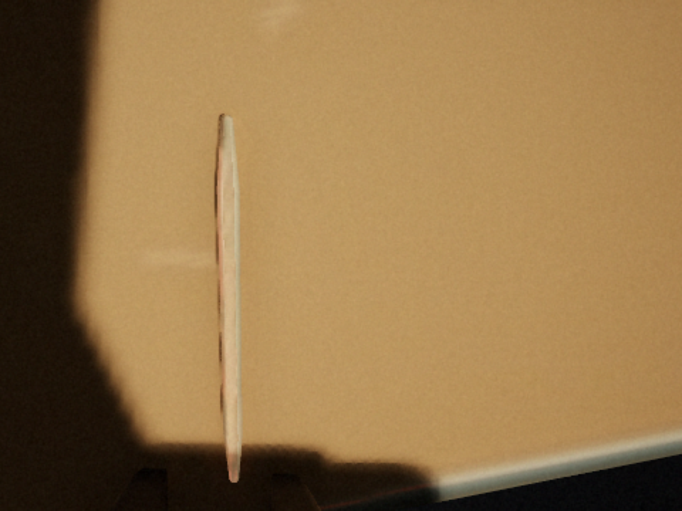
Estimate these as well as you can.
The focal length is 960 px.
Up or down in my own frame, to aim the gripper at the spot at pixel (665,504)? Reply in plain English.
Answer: To aim directly at the spot at pixel (665,504), the end effector must shift, in its own frame, down.
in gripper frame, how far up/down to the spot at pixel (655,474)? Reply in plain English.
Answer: The TCP, moving up or down in gripper coordinates to center on the spot at pixel (655,474), needs to go 14 cm down.
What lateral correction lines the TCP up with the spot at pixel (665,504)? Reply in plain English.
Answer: The lateral offset of the spot at pixel (665,504) from the gripper fingertips is 14 cm right.
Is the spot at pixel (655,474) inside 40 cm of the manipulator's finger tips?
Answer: yes
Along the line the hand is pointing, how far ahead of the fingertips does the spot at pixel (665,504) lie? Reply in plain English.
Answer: Along the tool axis, the spot at pixel (665,504) sits beyond the tool tip by 15 cm.
